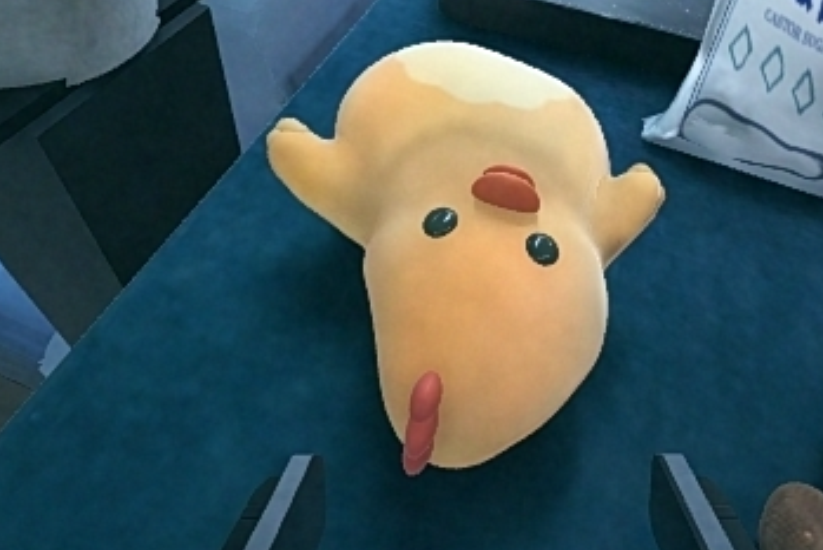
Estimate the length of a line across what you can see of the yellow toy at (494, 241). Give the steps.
Real size ~ 15.0 cm
Edges: (409, 47), (565, 401)
Size in pixels = sqrt((565 - 409)**2 + (401 - 47)**2) = 387 px
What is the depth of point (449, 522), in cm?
23.1
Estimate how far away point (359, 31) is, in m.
0.408
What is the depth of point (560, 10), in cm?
40.6
